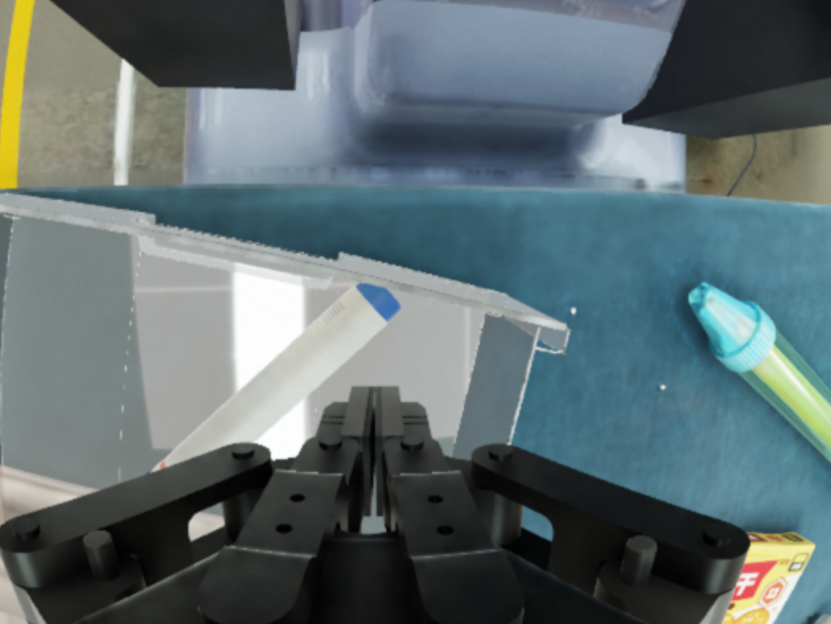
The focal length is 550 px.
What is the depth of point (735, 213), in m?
0.24
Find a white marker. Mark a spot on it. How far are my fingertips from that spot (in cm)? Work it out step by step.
Where the fingertips would meet: pixel (375, 426), depth ≈ 15.0 cm
White marker: pixel (288, 368), depth ≈ 18.2 cm
Forward = object depth - fingertip depth = 18.2 - 15.0 = 3.2 cm
Right of the fingertips ≈ -3.2 cm
Down from the fingertips ≈ -0.9 cm
Total distance = √(forward² + right² + down²) = √(3.2² + (-3.2)² + (-0.9)²) = 4.6 cm
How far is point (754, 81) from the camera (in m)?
0.37
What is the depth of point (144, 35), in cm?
32.8
